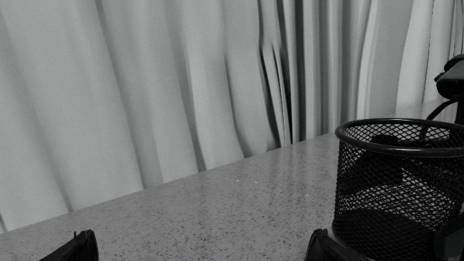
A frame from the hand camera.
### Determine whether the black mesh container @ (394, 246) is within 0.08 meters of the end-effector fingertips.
No

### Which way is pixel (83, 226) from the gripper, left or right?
Hmm, left.

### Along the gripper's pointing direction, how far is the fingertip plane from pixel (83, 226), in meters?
0.272 meters or so.

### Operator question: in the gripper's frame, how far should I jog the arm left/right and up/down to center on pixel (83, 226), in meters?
To line the gripper up with pixel (83, 226) in its own frame, it should move 0.198 meters left and 0.184 meters down.

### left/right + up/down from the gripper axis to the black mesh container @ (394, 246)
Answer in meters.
It's 0.162 meters right and 0.060 meters down in the gripper's frame.

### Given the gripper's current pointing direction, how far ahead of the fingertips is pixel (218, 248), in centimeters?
Roughly 17.5 centimeters ahead of the tips.

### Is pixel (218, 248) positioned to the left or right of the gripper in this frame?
Pixel (218, 248)? right.

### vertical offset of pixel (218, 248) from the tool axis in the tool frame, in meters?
The up/down offset of pixel (218, 248) from the tool axis, in the gripper frame, is 0.149 meters down.

